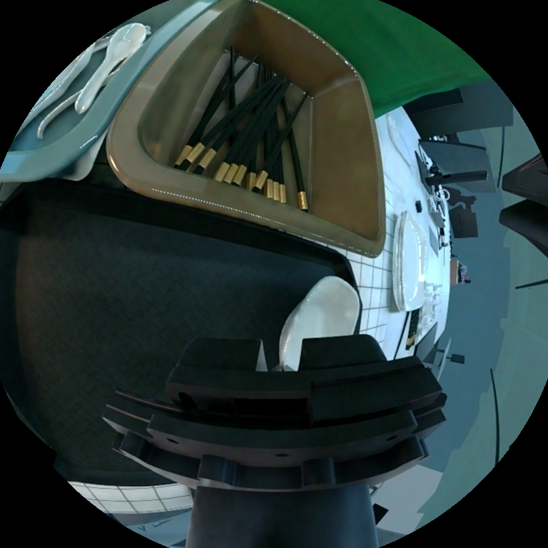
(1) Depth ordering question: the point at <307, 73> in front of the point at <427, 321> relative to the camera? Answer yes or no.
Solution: yes
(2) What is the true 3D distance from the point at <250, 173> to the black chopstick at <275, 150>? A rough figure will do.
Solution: approx 4cm
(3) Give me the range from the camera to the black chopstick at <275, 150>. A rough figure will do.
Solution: Close to 19cm.
